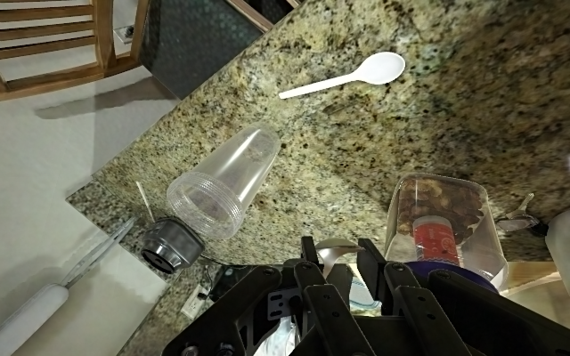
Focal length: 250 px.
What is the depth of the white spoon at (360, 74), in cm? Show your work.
Real size ≈ 13.1 cm
Edge pixels: (303, 94), (404, 60)
Size in the image = sqrt((404 - 303)^2 + (94 - 60)^2) = 107 px
Depth = focal length * real size / size in the image = 250 * 13.1 / 107 = 30.6 cm
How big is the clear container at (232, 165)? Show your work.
Real size ≈ 18.0 cm
Edge pixels: (184, 222), (279, 151)
Size in the image = sqrt((279 - 184)^2 + (222 - 151)^2) = 119 px
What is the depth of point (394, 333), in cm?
8.2
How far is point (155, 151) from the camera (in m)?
0.598
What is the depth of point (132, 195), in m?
0.806
